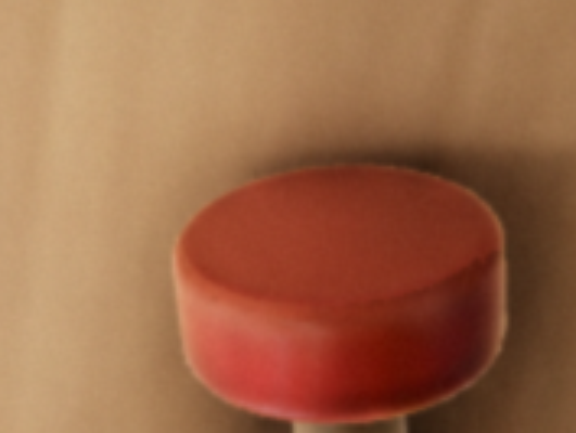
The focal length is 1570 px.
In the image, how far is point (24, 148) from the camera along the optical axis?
85mm

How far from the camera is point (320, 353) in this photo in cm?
7.1

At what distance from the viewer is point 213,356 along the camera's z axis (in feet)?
0.243

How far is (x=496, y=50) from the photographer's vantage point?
8.3 cm

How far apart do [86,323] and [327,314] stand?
2.3 centimetres

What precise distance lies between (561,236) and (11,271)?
1.21 inches

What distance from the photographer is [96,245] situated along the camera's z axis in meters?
0.087

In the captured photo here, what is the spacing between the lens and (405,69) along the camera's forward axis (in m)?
0.083

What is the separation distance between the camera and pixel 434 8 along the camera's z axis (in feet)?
0.268

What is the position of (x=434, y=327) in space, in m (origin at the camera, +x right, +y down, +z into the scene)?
(0.007, 0.005, 0.071)

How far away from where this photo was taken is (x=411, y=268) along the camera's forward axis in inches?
2.86

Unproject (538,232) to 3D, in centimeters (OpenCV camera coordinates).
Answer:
(1.4, 0.1, 8.7)

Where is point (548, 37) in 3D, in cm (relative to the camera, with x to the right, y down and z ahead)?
(1.4, -0.9, 8.2)

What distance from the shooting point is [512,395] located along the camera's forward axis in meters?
0.091
